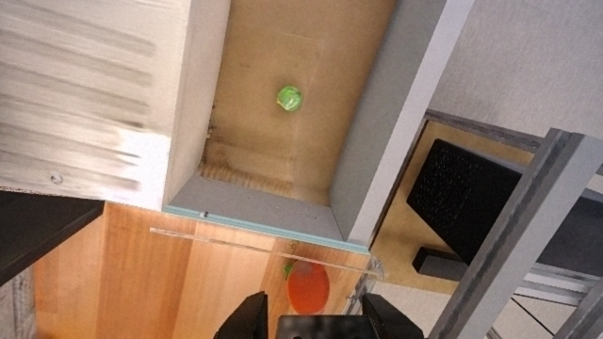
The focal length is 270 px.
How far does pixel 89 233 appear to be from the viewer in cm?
19.7

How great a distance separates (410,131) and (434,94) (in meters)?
0.610

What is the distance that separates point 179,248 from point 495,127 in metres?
0.415

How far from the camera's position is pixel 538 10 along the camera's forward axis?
67.0 centimetres

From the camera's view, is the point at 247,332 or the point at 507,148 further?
the point at 507,148

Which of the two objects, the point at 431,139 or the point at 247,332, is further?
the point at 431,139

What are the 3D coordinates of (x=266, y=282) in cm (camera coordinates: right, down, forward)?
(-3.0, 9.5, 22.6)

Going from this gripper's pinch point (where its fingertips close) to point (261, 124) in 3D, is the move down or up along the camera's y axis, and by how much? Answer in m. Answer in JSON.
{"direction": "up", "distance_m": 0.125}

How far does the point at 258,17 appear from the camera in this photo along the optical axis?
25.3 centimetres

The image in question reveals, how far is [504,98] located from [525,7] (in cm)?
21.9

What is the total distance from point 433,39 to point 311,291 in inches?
7.52

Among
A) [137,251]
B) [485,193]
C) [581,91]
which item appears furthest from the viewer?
[581,91]

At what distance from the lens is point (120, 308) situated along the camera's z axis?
22.3 cm

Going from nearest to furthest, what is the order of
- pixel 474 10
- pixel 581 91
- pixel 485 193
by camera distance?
pixel 485 193 → pixel 474 10 → pixel 581 91

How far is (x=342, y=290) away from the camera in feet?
0.775

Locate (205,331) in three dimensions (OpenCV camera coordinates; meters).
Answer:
(-0.085, 0.144, 0.239)

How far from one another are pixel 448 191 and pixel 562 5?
0.611 m

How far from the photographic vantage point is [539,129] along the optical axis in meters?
0.781

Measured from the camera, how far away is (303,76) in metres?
0.277

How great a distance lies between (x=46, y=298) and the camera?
214mm

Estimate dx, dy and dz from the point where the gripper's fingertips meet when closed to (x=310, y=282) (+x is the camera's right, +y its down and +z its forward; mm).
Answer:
(-1, 2, 42)

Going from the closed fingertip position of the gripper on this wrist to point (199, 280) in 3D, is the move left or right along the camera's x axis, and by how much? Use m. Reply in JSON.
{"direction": "left", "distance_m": 0.090}

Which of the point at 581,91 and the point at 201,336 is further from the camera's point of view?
the point at 581,91

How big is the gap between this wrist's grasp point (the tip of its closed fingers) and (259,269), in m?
0.086

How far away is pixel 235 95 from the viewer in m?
0.279

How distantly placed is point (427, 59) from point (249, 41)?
16.3 cm

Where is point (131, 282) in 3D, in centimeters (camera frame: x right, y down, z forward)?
(-13.6, 9.1, 21.5)
